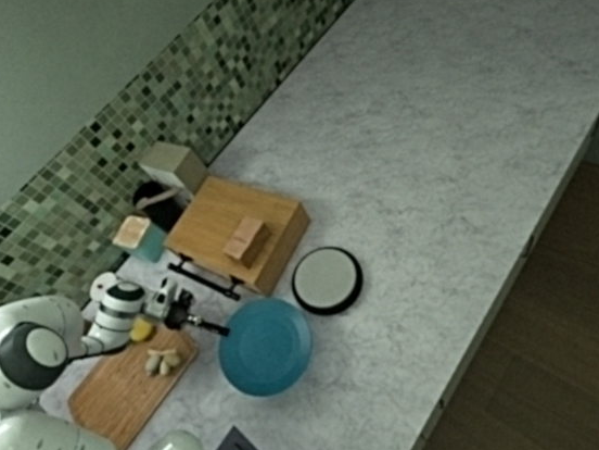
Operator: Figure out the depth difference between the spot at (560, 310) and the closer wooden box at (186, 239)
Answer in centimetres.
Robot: 48
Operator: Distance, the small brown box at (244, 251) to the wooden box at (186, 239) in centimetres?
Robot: 30
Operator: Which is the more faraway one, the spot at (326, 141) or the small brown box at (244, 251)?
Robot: spot at (326, 141)
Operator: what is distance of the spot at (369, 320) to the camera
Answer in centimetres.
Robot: 111
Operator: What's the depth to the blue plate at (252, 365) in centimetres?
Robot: 103
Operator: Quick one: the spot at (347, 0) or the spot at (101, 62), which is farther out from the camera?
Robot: spot at (347, 0)
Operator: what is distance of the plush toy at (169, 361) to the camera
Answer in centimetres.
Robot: 118
